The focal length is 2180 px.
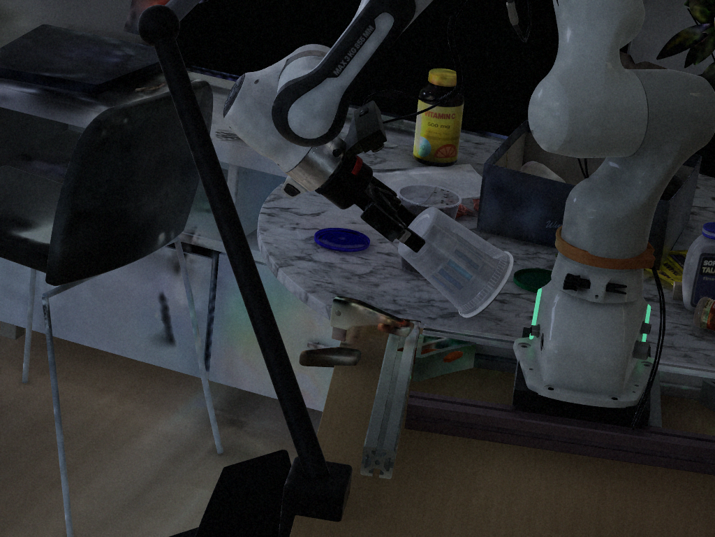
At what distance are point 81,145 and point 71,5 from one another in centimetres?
114.9

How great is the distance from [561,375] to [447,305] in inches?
21.40

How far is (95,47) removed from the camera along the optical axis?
4645 mm

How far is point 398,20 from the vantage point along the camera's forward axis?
2.917 m

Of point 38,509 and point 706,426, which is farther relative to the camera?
point 38,509

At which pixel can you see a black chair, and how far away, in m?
(43, 222), 4.060 m

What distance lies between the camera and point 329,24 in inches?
171.99

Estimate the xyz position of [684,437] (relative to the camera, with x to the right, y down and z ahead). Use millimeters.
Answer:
(406, 210, 2714)

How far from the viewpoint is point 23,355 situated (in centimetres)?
467.5

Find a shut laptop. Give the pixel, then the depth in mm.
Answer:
(35,61), 4502 mm

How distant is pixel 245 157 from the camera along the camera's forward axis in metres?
4.231

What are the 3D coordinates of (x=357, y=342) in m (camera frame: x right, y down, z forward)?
(0.000, 0.101, 2.953)

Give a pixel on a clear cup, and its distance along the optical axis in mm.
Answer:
(459, 273), 3147 mm

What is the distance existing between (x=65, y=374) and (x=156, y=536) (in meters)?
0.698

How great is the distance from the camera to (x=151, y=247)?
159.35 inches

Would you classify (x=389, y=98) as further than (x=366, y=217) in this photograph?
Yes

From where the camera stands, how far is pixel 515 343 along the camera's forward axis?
2844 millimetres

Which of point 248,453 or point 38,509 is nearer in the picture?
point 38,509

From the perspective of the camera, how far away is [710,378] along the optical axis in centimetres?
289.1

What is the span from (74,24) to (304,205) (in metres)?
1.446
